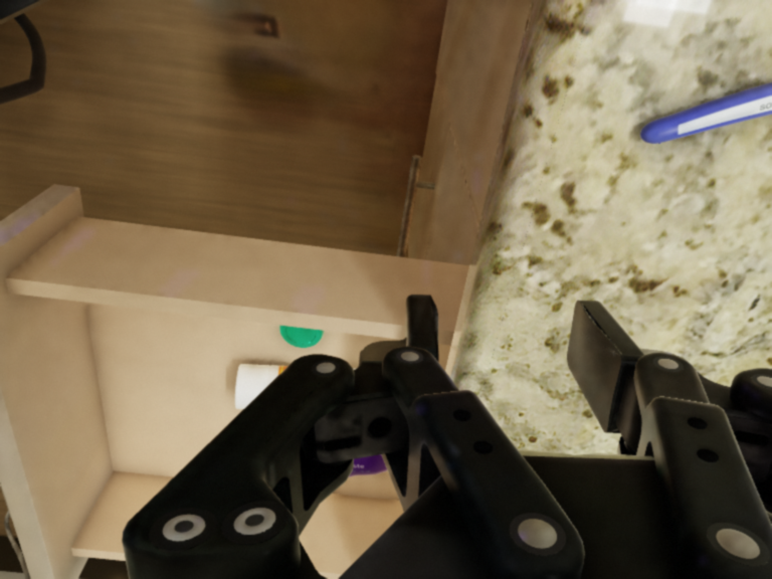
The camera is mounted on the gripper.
Measured against the claw, the toothbrush located at (715, 110) lies right.
The z-distance from the camera to the toothbrush located at (715, 110) is 0.189 m.
The straight-line distance between the gripper tips and the surface at (483, 222) is 0.079 m.
Centering the tool tip on the surface at (702, 22) calls for a sideways translation of 0.066 m to the right.
